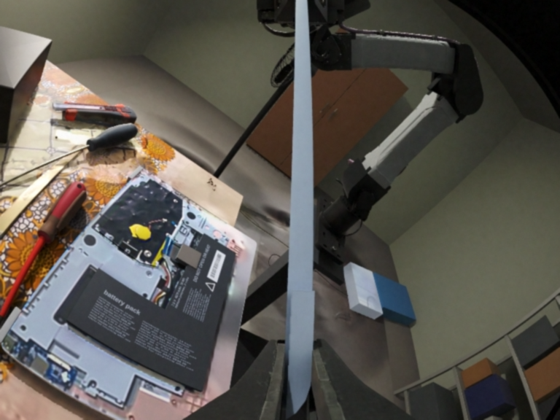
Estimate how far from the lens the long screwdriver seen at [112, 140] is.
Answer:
36.9 centimeters
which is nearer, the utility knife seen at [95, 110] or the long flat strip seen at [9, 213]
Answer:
the long flat strip
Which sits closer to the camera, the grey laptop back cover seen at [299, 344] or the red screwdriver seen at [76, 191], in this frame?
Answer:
the grey laptop back cover
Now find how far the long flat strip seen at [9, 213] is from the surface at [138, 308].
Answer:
18.0 centimeters
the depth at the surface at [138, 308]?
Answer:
24.7 centimeters
